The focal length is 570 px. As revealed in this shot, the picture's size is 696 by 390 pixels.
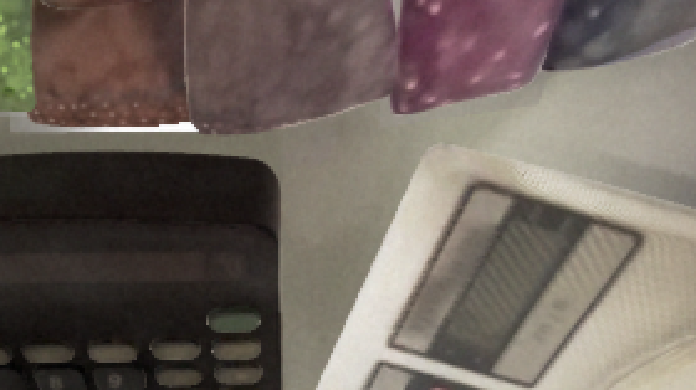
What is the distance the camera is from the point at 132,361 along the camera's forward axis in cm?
19.0

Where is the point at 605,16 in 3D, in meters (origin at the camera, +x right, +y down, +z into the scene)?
(0.062, -0.044, 0.147)

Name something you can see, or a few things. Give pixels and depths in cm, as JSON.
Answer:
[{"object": "black calculator", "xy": [120, 319], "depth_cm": 17.8}]

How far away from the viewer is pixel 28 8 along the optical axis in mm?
136

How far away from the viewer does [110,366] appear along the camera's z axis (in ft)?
0.617

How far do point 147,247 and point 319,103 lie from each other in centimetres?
6.0

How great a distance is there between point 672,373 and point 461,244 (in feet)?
0.262

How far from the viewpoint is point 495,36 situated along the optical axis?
152 mm

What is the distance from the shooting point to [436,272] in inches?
6.96

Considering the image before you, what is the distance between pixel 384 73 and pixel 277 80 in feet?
0.096

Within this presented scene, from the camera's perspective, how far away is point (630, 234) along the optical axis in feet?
0.556

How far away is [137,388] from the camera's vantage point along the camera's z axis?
19.6 centimetres

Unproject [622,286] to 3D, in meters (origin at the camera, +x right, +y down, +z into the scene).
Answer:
(0.082, 0.028, 0.179)

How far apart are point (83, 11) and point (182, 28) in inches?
0.94

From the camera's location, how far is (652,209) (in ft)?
0.594

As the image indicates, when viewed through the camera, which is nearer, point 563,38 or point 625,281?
point 563,38

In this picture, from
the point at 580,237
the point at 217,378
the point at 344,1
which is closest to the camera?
the point at 344,1

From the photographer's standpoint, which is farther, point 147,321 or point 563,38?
point 147,321
